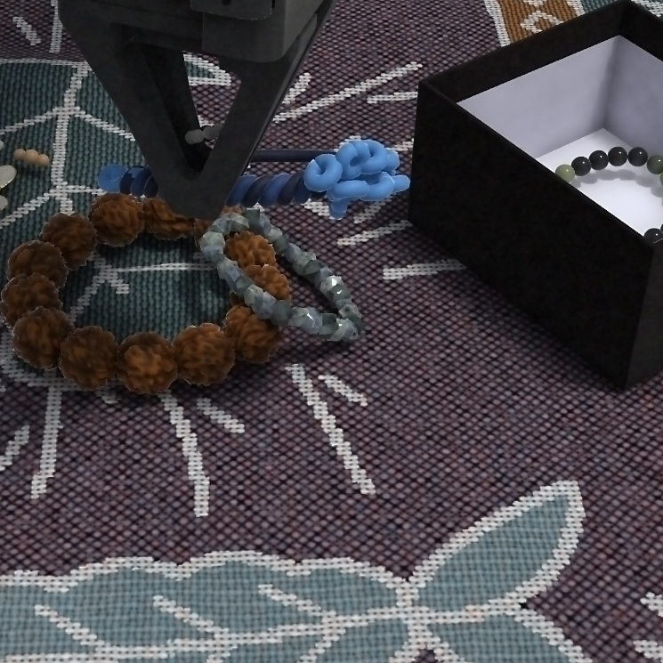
Q: How distant is the brown bead bracelet at <90, 351> from the blue twisted cord at <353, 167>? Round it.
A: 5 inches.
Q: How much more distant than the blue twisted cord at <353, 167> is the grey blue bead bracelet at <211, 241>? Round it.
A: 4 inches.
Q: Range to the brown bead bracelet at <90, 351>? Round it.
A: 21 inches.
Q: How far does pixel <149, 248> lie from the point of view of this shot? Round it.
A: 24 inches.
Q: How far away from the viewer does pixel <309, 105> sit? Round it.
A: 27 inches.
